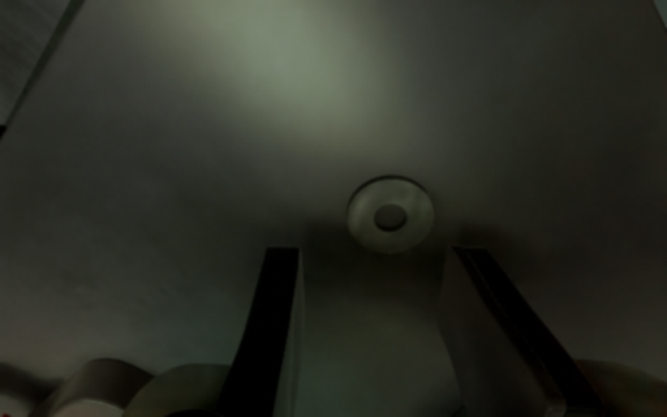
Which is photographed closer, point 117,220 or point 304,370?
point 117,220

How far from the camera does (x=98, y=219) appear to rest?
0.266 ft

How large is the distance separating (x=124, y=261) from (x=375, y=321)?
0.066 meters

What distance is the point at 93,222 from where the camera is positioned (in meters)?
0.082

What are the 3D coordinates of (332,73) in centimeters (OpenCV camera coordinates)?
(0.0, -2.4, 6.5)

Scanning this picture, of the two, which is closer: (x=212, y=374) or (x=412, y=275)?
(x=212, y=374)

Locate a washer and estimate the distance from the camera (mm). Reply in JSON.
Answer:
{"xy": [366, 226], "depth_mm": 79}

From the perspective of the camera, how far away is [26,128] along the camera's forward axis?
0.070 m

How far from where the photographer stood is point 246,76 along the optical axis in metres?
0.065

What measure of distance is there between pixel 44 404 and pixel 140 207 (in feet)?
0.278

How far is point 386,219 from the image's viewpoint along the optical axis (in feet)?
0.267

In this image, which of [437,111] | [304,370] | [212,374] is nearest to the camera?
[212,374]

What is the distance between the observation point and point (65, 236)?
3.29 inches

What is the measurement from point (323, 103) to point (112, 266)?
65 millimetres

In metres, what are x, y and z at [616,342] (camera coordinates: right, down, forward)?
(0.081, 0.038, 0.104)

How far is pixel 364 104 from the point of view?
0.068 metres

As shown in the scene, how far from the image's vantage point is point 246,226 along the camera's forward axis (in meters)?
0.082

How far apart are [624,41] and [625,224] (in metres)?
0.042
